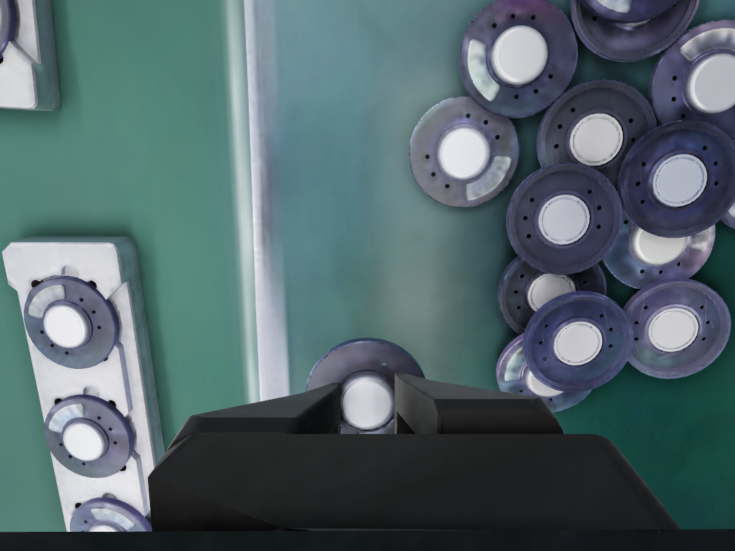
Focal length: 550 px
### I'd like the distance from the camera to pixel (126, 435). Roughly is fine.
Around 9 inches

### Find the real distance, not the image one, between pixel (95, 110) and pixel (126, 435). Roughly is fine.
Around 5 inches

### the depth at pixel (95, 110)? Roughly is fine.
Around 8 inches

